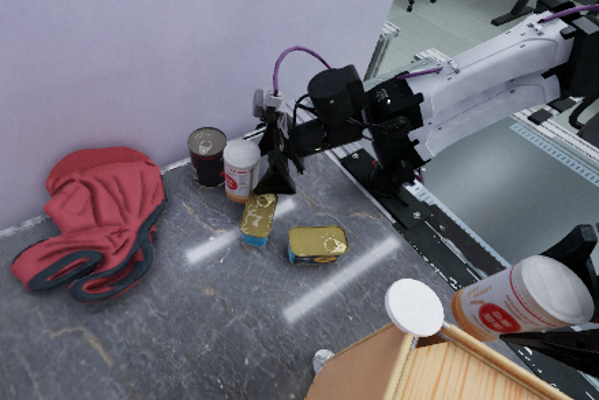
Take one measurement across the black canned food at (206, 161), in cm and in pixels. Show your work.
Actual size ≈ 12.4 cm
Opposite edges: (206, 126), (206, 188)
Size in pixels = 188 − 126 = 62 px
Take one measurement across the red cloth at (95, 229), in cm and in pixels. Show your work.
Actual size ≈ 27.8 cm
Opposite edges: (69, 292), (129, 149)
Size in pixels = √((129 − 69)² + (292 − 149)²) = 155 px
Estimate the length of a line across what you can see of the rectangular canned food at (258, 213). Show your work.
Actual size ≈ 9.4 cm
Opposite edges: (251, 244), (263, 194)
Size in pixels = √((263 − 251)² + (244 − 194)²) = 51 px
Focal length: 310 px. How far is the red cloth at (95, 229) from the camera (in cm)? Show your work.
Distance = focal length × actual size / size in pixels = 310 × 27.8 / 155 = 55.6 cm
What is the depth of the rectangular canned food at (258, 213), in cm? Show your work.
Distance = focal length × actual size / size in pixels = 310 × 9.4 / 51 = 57.1 cm
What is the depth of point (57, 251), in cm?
51.5
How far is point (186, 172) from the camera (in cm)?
66.0
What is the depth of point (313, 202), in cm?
62.9
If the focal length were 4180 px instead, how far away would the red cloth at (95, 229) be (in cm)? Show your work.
Distance = focal length × actual size / size in pixels = 4180 × 27.8 / 155 = 749.7 cm
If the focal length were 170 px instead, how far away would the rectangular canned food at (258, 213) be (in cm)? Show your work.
Distance = focal length × actual size / size in pixels = 170 × 9.4 / 51 = 31.3 cm
